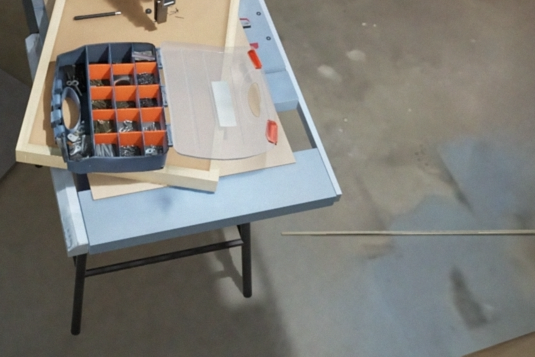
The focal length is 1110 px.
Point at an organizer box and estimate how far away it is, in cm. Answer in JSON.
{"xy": [204, 126], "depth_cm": 226.1}
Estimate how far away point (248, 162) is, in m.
2.298
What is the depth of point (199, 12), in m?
2.493
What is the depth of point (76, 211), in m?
2.187
